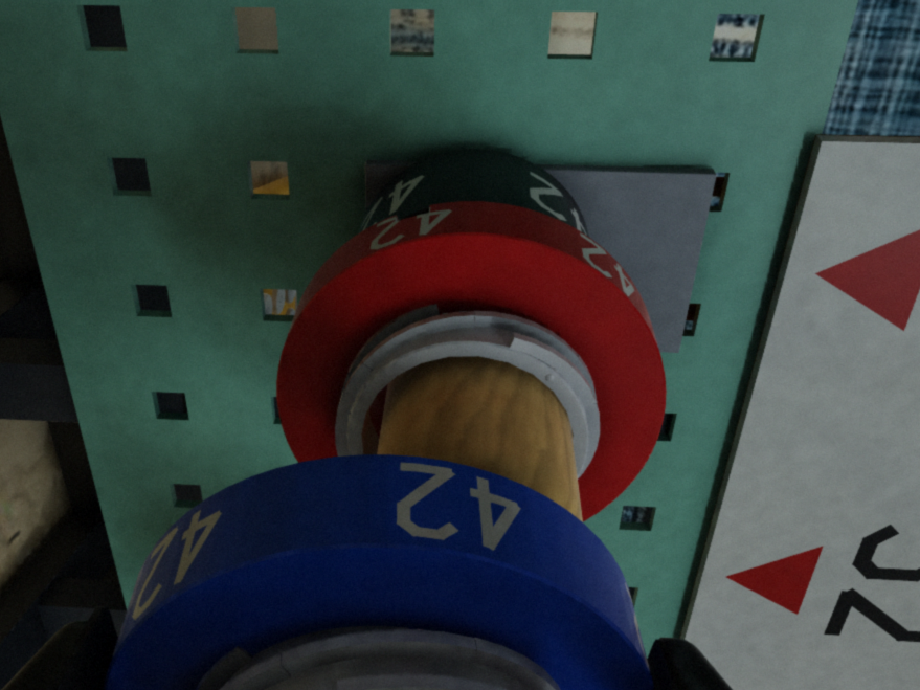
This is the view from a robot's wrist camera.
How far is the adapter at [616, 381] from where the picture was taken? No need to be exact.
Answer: 14 centimetres or so.
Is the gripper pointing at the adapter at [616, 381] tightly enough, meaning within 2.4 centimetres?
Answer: no
